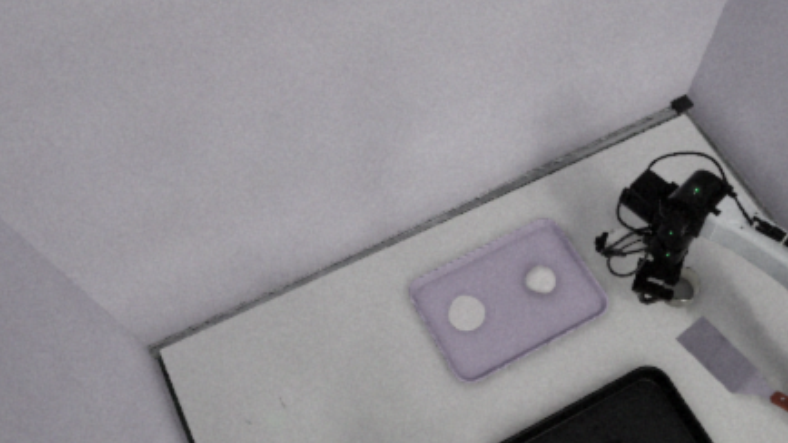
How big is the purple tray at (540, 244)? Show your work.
True size ≈ 31.3 cm
Edges: (432, 338), (582, 258)
Apparent size = √((582 − 432)² + (338 − 258)²) = 170 px
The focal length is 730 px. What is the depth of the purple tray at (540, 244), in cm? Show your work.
Depth = focal length × true size ÷ apparent size = 730 × 31.3 ÷ 170 = 134.4 cm
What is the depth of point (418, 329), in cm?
128.0
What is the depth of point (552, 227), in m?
1.36
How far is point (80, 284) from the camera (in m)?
1.05
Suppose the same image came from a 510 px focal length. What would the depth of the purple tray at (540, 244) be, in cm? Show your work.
Depth = focal length × true size ÷ apparent size = 510 × 31.3 ÷ 170 = 93.9 cm
